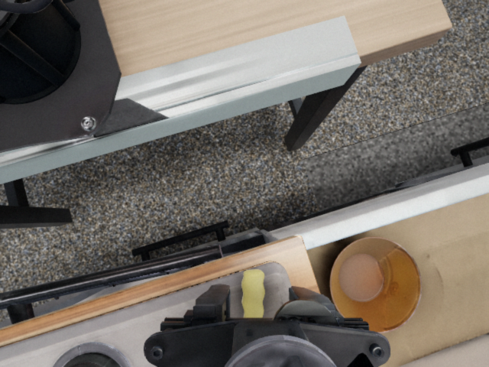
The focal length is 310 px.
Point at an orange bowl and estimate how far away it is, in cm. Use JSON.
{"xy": [384, 274], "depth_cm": 31.1}
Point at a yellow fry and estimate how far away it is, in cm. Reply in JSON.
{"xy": [254, 306], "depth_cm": 19.6}
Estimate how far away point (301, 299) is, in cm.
13.9
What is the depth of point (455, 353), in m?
0.297
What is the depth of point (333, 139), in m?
0.775
